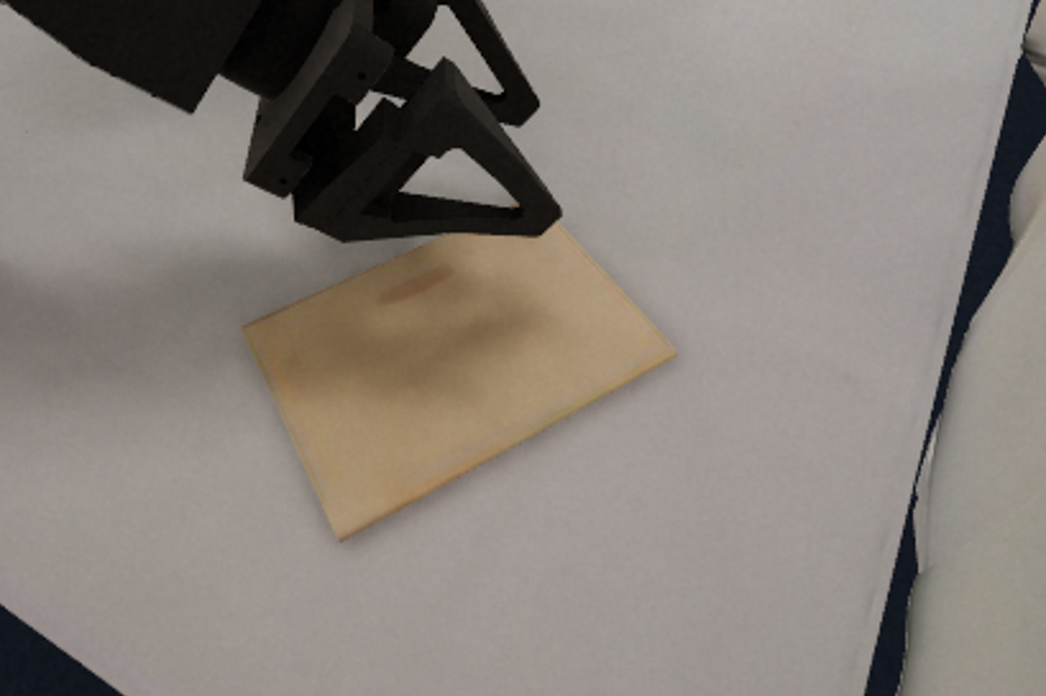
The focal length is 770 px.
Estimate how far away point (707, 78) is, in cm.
41.3
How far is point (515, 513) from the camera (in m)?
0.262
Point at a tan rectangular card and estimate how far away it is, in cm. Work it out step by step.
Location: (364, 395)
Edge pixels: (289, 434), (608, 275)
Size in pixels = √((608 − 289)² + (434 − 275)²) = 356 px
Actual size ≈ 14.1 cm
Distance from the camera = focal length × actual size ÷ size in pixels = 770 × 14.1 ÷ 356 = 30.5 cm
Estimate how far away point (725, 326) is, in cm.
30.9
